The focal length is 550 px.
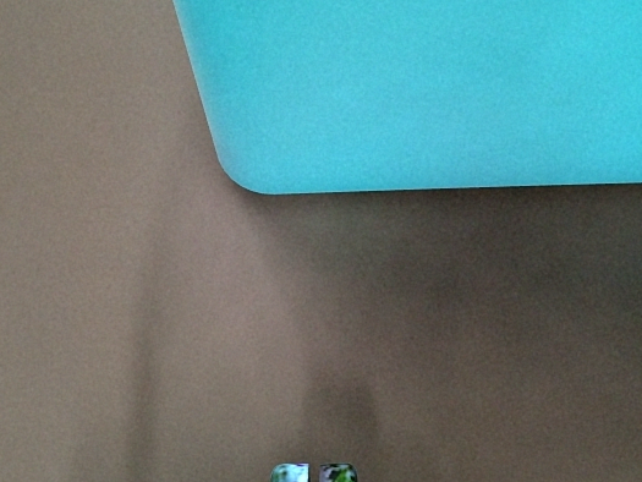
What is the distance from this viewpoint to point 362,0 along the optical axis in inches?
3.02

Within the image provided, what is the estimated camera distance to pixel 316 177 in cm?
13.3

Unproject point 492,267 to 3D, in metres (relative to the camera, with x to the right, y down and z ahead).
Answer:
(0.043, 0.007, 0.136)

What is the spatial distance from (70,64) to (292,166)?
77 millimetres

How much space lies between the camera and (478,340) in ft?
0.43

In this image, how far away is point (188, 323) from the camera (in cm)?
13.5

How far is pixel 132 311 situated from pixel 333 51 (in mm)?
83

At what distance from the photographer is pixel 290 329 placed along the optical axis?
134 millimetres

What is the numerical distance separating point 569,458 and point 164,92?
138mm

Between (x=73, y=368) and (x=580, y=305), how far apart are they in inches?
4.86

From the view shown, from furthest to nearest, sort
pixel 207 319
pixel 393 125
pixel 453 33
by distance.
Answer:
pixel 207 319
pixel 393 125
pixel 453 33

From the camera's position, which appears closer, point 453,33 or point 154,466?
point 453,33

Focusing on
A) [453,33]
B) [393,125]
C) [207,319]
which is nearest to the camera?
[453,33]

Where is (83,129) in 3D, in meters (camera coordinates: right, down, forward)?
(-0.064, -0.030, 0.149)

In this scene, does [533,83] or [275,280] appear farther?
[275,280]

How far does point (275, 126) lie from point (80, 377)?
7.6 centimetres

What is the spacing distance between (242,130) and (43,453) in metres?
0.09

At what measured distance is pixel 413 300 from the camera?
13.5cm

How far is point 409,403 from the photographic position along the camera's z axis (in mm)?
129

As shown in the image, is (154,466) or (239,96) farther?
(154,466)

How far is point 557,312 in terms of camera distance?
133mm

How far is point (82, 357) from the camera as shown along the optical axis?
5.27 inches

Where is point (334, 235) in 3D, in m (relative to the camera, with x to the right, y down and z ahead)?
(0.004, -0.002, 0.140)
